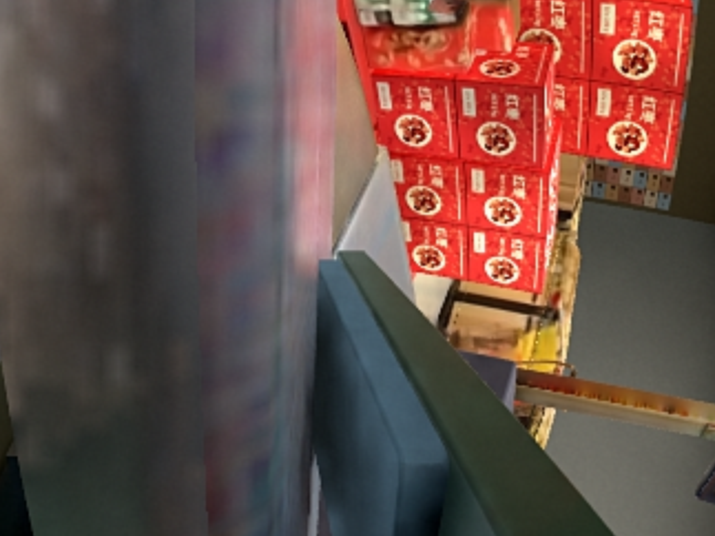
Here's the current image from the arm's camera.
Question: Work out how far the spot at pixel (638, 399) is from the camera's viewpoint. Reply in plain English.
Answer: By my estimate, the spot at pixel (638, 399) is 57.4 centimetres from the camera.

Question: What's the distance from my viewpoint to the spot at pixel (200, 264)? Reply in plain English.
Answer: From where the picture was taken, the spot at pixel (200, 264) is about 1.9 centimetres away.

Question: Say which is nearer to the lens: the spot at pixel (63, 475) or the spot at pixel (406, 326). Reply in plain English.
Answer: From the camera's viewpoint, the closer of the spot at pixel (63, 475) and the spot at pixel (406, 326) is the spot at pixel (63, 475).

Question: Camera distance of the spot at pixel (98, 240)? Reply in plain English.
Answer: From the viewpoint of this photo, the spot at pixel (98, 240) is 1.8 centimetres away.

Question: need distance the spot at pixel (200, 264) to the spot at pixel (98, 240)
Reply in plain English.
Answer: Between the spot at pixel (200, 264) and the spot at pixel (98, 240), the distance is 0.3 centimetres.

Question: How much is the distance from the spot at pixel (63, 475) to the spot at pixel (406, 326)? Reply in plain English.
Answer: Measured point to point, the spot at pixel (63, 475) and the spot at pixel (406, 326) are 4.0 centimetres apart.

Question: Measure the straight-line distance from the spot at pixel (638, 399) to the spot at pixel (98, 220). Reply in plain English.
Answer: Taking depth into account, the spot at pixel (638, 399) and the spot at pixel (98, 220) are 62.9 centimetres apart.

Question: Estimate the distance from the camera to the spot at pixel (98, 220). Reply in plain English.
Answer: The spot at pixel (98, 220) is at a depth of 1.8 centimetres.

